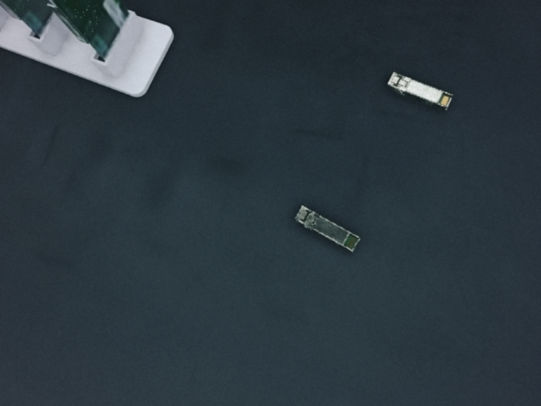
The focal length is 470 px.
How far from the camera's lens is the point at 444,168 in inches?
16.04

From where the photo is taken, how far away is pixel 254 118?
44.1 centimetres

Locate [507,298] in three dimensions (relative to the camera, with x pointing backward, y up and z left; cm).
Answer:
(-37.6, -7.7, -19.1)

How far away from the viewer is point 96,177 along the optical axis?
17.56 inches

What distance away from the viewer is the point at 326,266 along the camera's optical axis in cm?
40.0

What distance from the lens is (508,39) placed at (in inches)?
16.87

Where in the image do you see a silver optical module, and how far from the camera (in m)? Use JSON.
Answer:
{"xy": [412, 90], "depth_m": 0.419}

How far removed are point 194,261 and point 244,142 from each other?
0.119m

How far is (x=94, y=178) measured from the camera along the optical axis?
446mm

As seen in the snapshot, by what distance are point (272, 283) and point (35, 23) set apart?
0.331 meters

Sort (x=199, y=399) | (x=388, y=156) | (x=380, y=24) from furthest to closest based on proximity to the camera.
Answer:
(x=380, y=24), (x=388, y=156), (x=199, y=399)

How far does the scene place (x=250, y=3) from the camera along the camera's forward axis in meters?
0.471

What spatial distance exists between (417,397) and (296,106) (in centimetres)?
27.0

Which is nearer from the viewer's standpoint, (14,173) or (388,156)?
(388,156)

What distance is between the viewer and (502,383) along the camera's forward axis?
1.189ft

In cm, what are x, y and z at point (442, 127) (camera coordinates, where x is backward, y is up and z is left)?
(-41.6, 6.7, -15.3)

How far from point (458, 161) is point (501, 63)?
102 mm

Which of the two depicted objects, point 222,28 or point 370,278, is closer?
point 370,278
